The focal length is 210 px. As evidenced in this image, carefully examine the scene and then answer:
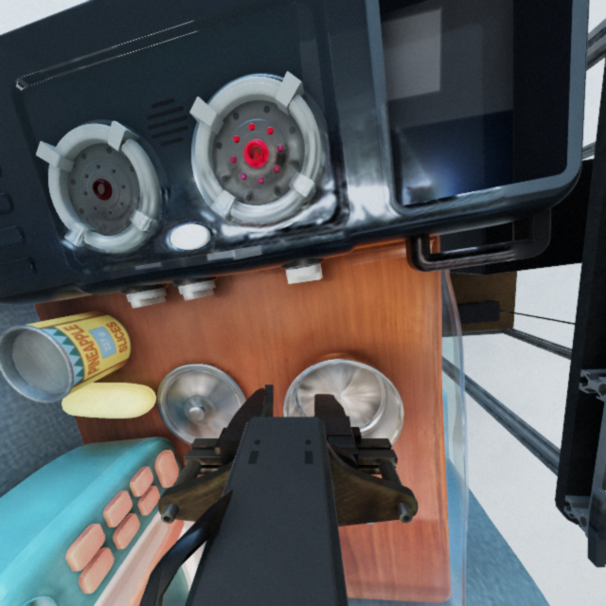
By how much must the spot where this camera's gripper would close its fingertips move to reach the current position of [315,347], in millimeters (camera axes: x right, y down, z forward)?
(18, -24, 50)

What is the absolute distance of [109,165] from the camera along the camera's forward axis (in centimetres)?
14.5

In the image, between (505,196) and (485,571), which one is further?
(485,571)

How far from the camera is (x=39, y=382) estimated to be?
0.18m

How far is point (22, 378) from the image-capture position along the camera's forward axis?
0.18 meters

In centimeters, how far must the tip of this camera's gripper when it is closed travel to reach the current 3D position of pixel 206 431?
13.9

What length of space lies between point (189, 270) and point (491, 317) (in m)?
0.80

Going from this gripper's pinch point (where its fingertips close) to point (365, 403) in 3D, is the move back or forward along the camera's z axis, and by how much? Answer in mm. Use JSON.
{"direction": "forward", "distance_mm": 54}

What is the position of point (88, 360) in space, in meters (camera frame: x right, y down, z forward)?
(-0.181, 0.048, 0.179)

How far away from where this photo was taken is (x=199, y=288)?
170 mm

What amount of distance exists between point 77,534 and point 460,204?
32.9 cm

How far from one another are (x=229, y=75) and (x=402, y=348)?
23.3 centimetres

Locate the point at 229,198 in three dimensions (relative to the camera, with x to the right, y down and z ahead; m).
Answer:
(-0.046, -0.066, 0.133)

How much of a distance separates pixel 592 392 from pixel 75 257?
1.484ft

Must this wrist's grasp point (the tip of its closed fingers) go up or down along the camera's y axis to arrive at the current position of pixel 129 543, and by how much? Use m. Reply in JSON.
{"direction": "down", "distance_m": 0.131}

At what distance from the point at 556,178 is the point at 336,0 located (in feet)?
0.51

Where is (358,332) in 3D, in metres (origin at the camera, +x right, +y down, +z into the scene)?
(0.050, 0.027, 0.192)

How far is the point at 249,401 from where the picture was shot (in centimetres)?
12.5

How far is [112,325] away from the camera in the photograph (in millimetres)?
207

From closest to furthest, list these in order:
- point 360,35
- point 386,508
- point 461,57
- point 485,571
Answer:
point 386,508 < point 360,35 < point 461,57 < point 485,571

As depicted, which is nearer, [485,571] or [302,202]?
[302,202]

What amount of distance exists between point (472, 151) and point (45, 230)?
314 millimetres

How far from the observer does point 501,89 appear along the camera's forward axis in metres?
0.14

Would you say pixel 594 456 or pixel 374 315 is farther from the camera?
pixel 594 456

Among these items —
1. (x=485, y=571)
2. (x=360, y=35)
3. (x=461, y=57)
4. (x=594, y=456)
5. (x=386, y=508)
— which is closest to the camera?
(x=386, y=508)

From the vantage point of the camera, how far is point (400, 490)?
0.268 ft

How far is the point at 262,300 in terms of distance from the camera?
0.20 metres
